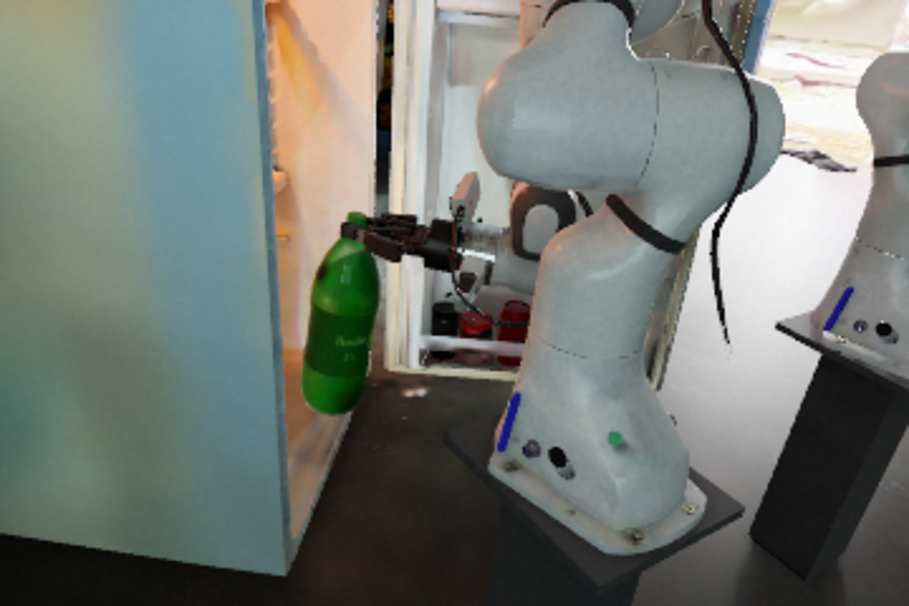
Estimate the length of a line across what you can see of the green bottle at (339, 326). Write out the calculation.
True size ≈ 10.1 cm
Opposite edges: (308, 321), (373, 333)
Size in the image = √((373 − 308)² + (333 − 321)²) = 66 px
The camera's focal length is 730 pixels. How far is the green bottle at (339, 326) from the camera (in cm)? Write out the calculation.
Distance from the camera = focal length × true size ÷ size in the image = 730 × 10.1 ÷ 66 = 111.7 cm
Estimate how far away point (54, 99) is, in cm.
77.2
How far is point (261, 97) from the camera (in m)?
0.752
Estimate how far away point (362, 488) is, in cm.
127.5
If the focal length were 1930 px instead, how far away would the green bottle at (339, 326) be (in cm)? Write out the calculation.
Distance from the camera = focal length × true size ÷ size in the image = 1930 × 10.1 ÷ 66 = 295.3 cm
